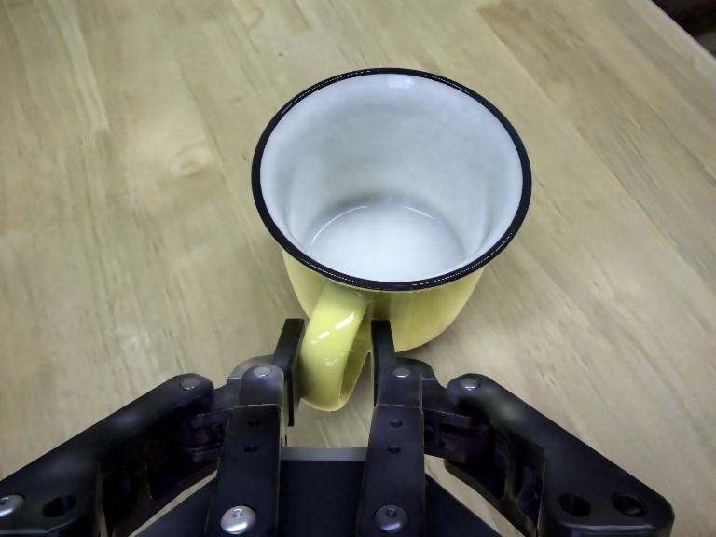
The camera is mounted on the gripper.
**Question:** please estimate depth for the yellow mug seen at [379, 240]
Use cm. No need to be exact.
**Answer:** about 24 cm

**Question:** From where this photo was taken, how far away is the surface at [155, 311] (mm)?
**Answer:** about 238 mm

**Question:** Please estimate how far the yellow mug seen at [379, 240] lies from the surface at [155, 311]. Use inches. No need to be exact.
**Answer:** about 5 in

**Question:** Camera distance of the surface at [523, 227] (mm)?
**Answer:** about 260 mm

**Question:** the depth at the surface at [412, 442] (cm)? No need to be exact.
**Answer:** about 10 cm

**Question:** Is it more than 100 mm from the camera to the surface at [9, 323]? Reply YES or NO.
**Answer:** YES

